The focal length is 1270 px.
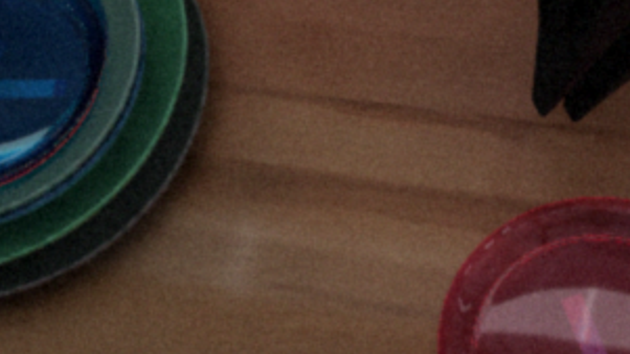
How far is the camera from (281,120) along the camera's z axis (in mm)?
727

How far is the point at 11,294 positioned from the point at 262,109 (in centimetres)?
17.6

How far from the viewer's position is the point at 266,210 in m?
0.703

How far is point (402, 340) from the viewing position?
65.3 centimetres

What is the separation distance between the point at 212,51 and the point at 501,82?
17.3cm

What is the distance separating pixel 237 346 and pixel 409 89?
0.578ft

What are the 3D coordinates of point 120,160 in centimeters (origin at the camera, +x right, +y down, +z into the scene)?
(-11.0, -0.9, 71.5)

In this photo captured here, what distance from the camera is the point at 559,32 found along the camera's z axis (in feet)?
1.983

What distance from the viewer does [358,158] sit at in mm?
706

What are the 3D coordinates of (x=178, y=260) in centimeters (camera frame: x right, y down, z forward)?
(-7.5, 4.6, 69.9)

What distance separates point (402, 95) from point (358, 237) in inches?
3.55

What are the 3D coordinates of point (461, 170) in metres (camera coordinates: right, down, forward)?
(0.080, -0.003, 0.691)

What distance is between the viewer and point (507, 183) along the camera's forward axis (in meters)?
0.682

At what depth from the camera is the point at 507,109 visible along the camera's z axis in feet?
2.304

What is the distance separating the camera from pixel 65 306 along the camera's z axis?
2.294 ft

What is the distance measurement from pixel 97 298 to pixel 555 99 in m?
0.273

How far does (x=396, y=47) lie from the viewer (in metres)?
0.735

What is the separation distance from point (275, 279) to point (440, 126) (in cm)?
12.6
